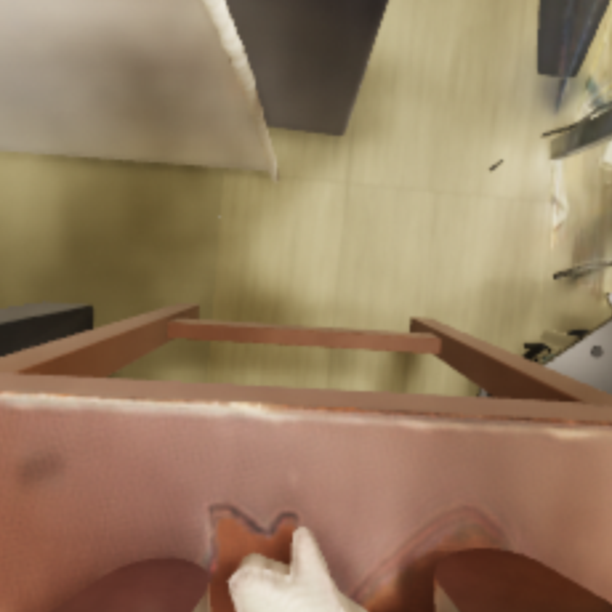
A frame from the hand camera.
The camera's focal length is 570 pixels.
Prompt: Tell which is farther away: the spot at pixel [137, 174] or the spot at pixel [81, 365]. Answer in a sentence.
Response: The spot at pixel [137, 174] is more distant.

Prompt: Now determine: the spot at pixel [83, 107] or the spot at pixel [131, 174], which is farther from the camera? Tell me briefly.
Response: Probably the spot at pixel [131, 174].

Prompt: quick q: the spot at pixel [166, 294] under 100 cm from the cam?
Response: Yes

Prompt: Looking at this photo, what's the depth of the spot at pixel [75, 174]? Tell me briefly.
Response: Roughly 83.6 cm.

